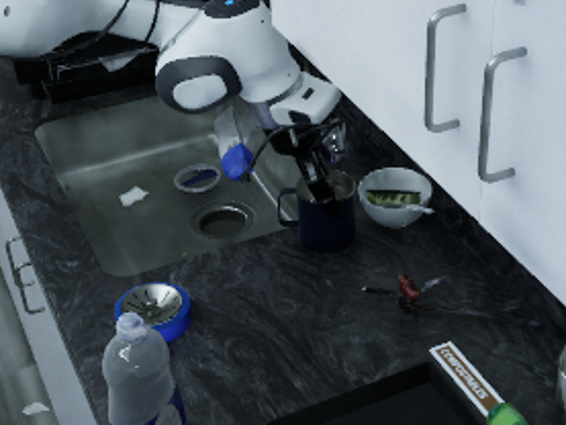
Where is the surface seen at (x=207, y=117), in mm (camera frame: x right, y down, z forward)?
(-152, -192, 2083)

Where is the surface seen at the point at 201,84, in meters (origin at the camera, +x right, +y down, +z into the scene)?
(-0.104, -0.163, 1.315)

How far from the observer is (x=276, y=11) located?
45.10 inches

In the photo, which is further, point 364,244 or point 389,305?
point 364,244

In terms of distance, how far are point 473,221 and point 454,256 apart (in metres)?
0.063

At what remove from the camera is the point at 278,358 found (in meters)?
1.386

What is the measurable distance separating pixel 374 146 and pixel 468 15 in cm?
100.6

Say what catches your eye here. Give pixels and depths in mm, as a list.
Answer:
- dish soap bottle (150, 385): 1076 mm

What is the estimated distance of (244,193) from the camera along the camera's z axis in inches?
77.70

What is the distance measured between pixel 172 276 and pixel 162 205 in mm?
432

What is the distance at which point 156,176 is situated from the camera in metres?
2.035

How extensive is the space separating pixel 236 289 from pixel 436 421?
385 millimetres

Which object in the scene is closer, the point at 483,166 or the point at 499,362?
the point at 483,166

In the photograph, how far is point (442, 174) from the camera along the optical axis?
884 mm

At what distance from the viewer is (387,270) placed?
1.525 m

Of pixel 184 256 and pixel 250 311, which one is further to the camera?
pixel 184 256

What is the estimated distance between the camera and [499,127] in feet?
2.537

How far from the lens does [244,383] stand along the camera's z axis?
53.27 inches
